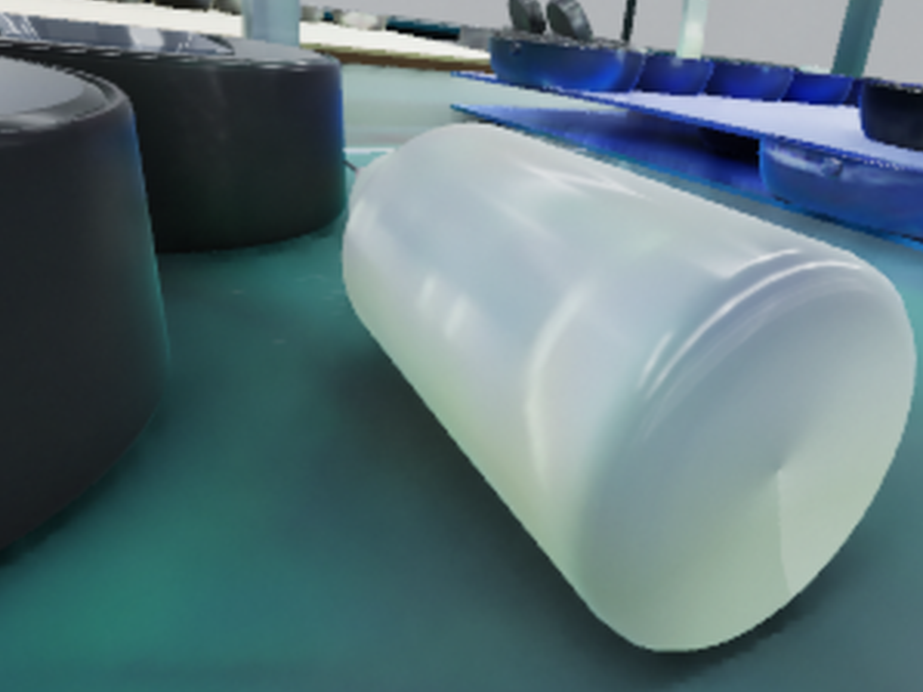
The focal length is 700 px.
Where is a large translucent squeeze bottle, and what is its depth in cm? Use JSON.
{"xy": [770, 350], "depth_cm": 5.5}
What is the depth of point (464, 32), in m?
1.087
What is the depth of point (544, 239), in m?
0.069
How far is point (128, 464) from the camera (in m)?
0.084
